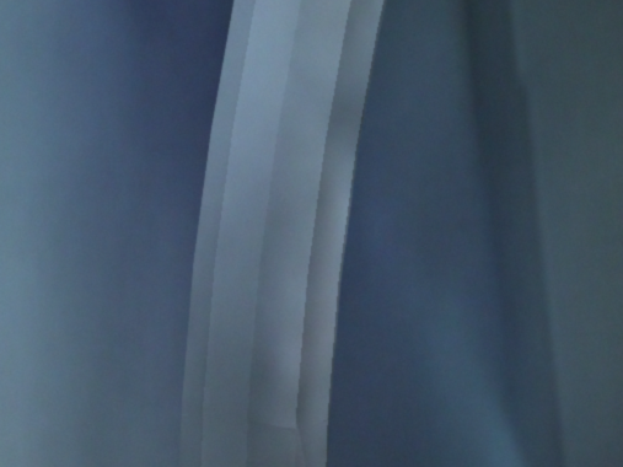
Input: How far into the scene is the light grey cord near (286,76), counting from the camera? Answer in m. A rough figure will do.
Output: 0.09 metres
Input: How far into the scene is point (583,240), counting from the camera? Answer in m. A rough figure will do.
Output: 0.14 metres
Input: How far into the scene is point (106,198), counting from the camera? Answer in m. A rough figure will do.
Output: 0.15 metres
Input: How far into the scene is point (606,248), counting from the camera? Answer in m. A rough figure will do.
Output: 0.14 metres
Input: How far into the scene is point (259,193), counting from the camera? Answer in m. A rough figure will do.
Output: 0.09 metres
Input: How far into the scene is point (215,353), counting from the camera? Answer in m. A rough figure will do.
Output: 0.09 metres
